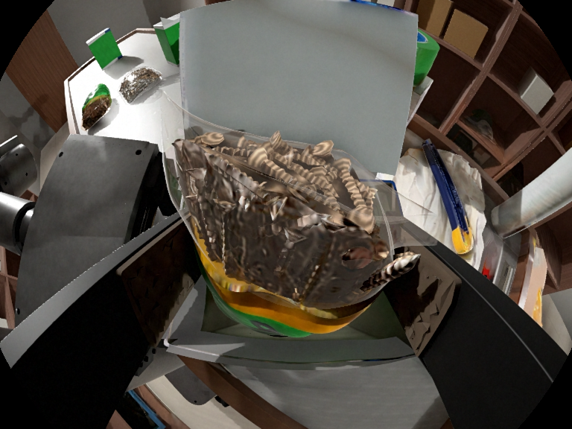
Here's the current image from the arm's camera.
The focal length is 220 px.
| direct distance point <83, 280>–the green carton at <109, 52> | 0.88 m. |
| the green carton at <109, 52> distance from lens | 0.41 m. |
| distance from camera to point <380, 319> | 0.10 m. |
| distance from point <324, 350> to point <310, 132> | 0.08 m. |
